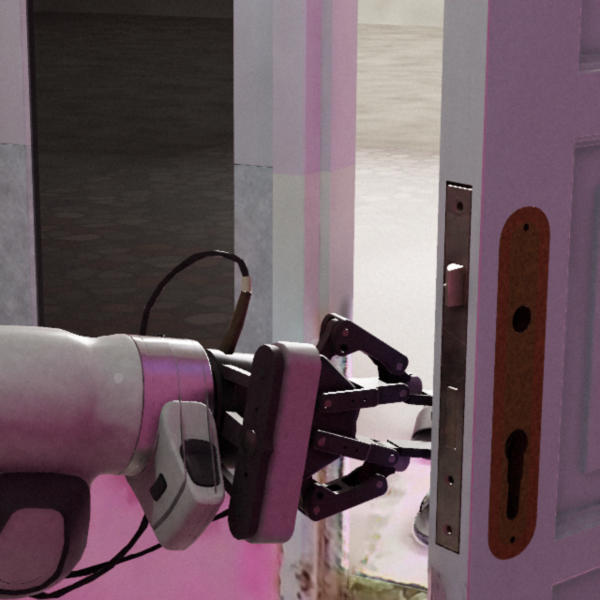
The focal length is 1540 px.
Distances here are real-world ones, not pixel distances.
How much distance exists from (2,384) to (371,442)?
0.880 feet

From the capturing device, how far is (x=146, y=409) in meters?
0.921

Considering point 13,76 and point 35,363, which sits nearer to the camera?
point 35,363

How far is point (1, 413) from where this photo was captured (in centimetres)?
88.6

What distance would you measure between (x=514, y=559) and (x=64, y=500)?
11.92 inches

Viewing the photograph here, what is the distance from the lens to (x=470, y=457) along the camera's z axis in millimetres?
970

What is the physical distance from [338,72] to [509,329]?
0.893m

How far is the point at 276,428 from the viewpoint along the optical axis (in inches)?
35.63

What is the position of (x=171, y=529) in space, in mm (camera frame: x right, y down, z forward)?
(-78, 139, 932)

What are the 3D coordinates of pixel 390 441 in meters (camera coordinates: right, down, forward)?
(0.062, 0.096, 1.051)

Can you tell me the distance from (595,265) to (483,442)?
0.486ft

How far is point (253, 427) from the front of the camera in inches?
35.89

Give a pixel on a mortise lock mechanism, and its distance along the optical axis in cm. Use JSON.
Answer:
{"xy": [455, 273], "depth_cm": 94.7}

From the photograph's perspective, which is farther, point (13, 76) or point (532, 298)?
point (13, 76)

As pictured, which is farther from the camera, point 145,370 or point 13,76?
point 13,76

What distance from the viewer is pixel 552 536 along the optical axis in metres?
1.037

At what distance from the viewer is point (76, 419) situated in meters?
0.904

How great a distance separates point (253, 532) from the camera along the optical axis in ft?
2.990
